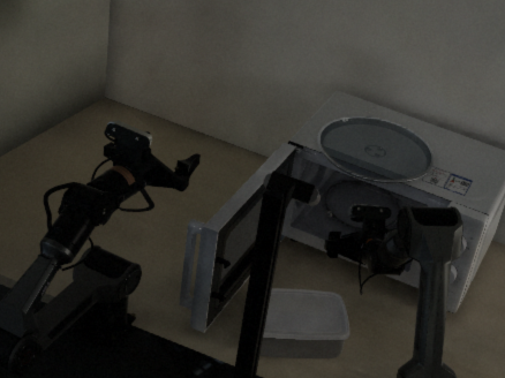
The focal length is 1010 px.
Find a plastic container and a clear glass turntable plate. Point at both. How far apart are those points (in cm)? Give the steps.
Plastic container: pixel (294, 352), depth ≈ 190.0 cm
Clear glass turntable plate: pixel (391, 159), depth ≈ 206.8 cm
Difference across the image ≈ 41.2 cm
Depth difference = 206.8 - 190.0 = 16.8 cm
Total distance = √(difference across the image² + depth difference²) = √(41.2² + 16.8²) = 44.5 cm
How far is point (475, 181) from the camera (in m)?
2.068
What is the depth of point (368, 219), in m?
2.001
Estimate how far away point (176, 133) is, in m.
2.484
